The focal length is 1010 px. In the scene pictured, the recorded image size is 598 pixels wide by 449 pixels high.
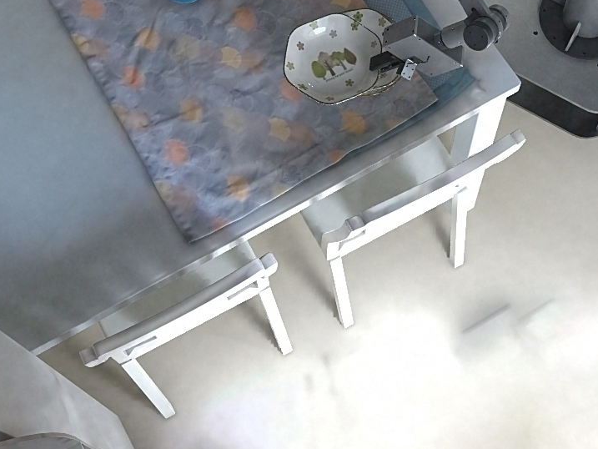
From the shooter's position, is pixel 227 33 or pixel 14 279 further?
pixel 227 33

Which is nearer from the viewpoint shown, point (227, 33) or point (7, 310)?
point (7, 310)

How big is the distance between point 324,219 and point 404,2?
0.529m

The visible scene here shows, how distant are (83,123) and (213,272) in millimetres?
454

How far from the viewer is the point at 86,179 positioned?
6.766 ft

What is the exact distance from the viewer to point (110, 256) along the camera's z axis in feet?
6.572

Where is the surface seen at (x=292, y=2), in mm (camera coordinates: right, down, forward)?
(-15, -482, 2169)

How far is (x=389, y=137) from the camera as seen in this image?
2058mm

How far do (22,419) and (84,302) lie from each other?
16.34 inches

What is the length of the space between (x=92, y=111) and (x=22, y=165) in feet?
0.592

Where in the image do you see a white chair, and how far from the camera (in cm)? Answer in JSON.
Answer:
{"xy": [357, 208], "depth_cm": 233.9}

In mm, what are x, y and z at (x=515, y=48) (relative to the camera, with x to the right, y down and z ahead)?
(568, -460, 2601)

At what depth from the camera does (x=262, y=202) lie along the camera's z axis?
2.019 m

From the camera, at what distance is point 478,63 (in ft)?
6.903

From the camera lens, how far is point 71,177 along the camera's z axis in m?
2.066

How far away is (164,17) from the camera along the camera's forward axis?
216.6 cm

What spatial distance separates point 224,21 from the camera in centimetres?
216.2
